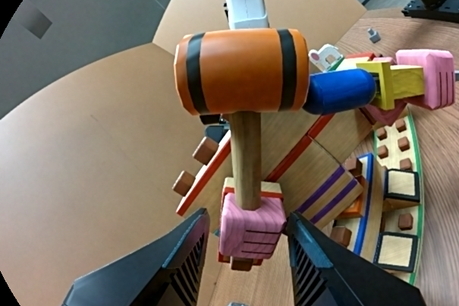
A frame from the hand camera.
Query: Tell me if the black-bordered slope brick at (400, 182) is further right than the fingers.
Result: Yes
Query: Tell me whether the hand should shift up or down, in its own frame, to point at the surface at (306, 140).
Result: Up
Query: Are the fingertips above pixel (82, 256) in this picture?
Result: Yes
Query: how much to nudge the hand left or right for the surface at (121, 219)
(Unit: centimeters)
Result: Left 28.9 centimeters
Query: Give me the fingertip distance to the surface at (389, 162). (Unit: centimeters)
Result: 19.4 centimeters
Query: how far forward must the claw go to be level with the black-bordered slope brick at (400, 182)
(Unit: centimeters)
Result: 3.7 centimeters
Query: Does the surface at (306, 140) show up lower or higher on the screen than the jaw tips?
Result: Higher
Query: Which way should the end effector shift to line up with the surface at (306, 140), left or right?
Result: Right
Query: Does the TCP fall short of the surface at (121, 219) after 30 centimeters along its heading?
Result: No
